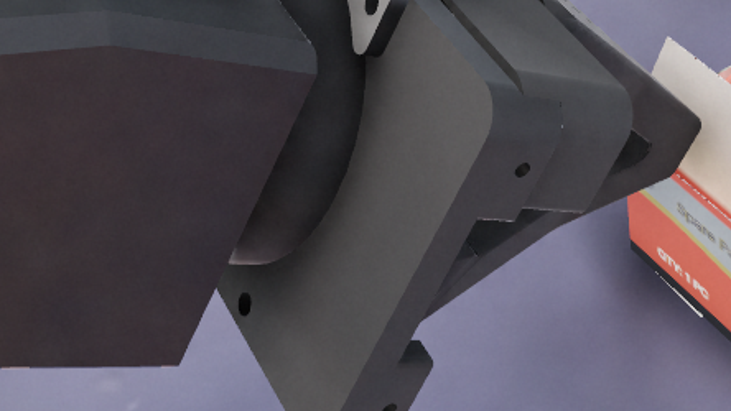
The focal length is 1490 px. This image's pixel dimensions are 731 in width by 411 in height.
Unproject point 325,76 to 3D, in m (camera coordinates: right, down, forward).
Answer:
(-0.006, -0.019, 0.217)

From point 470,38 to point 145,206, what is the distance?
0.167 ft

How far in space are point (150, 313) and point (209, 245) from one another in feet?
0.042

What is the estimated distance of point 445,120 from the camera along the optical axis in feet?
0.673

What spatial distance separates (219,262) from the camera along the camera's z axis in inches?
8.25

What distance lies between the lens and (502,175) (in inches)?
8.02

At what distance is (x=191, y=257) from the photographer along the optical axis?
0.677ft

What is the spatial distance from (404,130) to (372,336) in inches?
1.18

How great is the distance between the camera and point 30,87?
0.177 m

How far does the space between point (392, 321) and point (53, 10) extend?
67 mm

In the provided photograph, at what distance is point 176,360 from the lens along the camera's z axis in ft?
0.716

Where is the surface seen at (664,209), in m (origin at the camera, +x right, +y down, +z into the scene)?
(0.066, 0.001, 0.325)

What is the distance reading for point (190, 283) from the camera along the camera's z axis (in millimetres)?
210

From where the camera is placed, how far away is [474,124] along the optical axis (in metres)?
0.200

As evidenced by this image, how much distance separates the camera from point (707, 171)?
0.303 meters

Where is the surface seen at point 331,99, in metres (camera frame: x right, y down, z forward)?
(-0.005, -0.016, 0.218)
